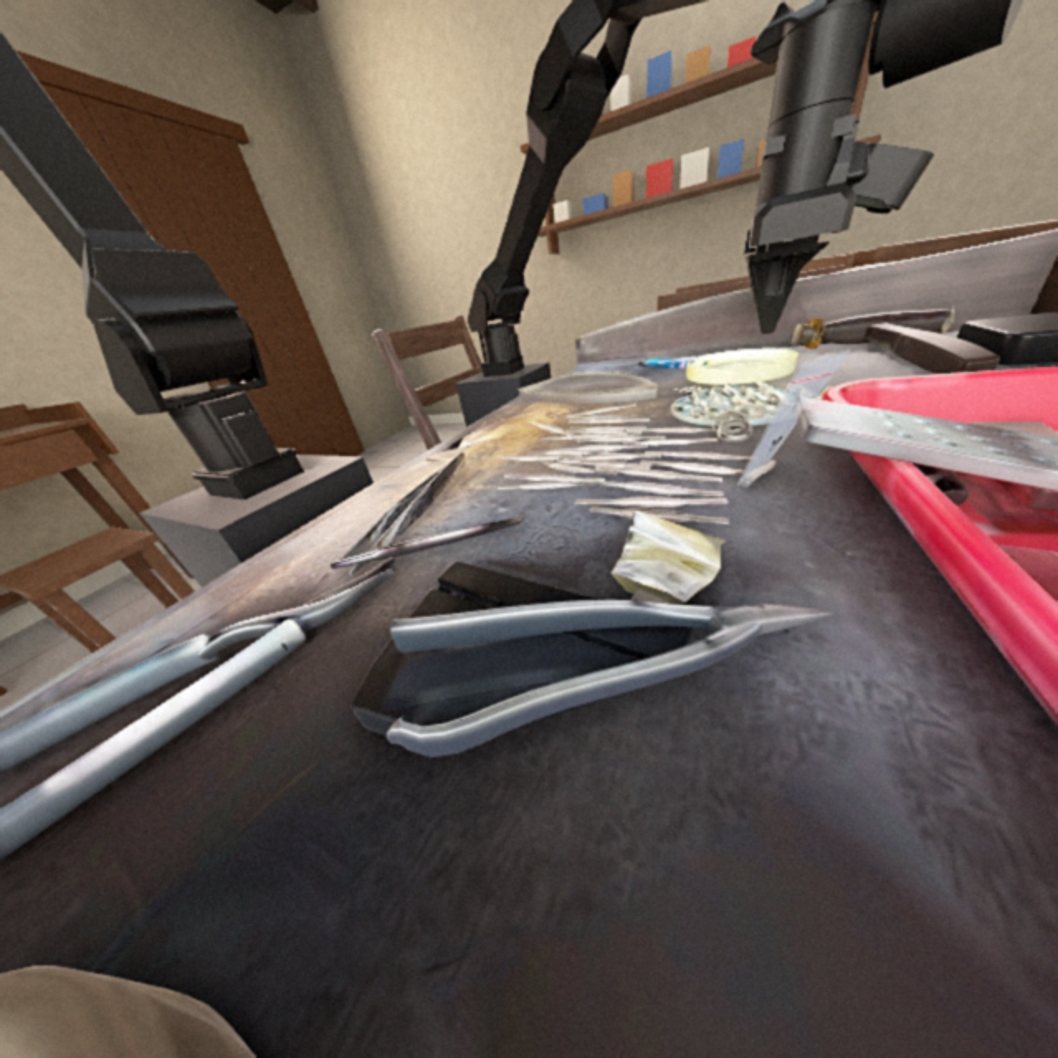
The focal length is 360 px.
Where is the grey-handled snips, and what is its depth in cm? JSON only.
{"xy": [508, 713], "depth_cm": 8.5}
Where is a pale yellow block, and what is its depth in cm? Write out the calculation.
Position in the image: (660, 577)
Opposite edges: (623, 551), (712, 581)
Apparent size = √((712 − 623)² + (581 − 551)²) = 94 px
Actual size ≈ 3.4 cm
Depth = focal length × actual size / apparent size = 360 × 3.4 / 94 = 13.0 cm
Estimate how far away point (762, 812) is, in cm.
7.8
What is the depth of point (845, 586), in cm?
12.7
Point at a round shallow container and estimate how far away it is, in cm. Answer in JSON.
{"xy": [757, 361], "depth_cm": 42.8}
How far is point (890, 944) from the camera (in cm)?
6.1
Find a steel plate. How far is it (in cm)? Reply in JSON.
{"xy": [858, 428], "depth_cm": 13.5}
